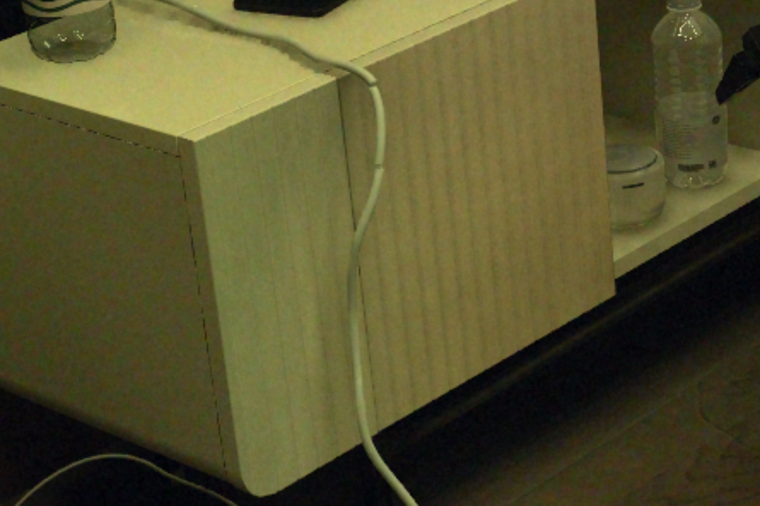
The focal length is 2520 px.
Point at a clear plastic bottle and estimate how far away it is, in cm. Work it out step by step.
Location: (702, 134)
Edges: (685, 8), (694, 187)
Span in the image = √((694 − 685)² + (187 − 8)²) = 179 px
Physical span ≈ 16.9 cm
Depth = focal length × physical span ÷ span in the image = 2520 × 16.9 ÷ 179 = 237.9 cm
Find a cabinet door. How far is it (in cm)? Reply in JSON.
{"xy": [516, 192], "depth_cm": 206.1}
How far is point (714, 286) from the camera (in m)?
2.501
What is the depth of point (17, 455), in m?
2.217
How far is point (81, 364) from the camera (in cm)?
198.2
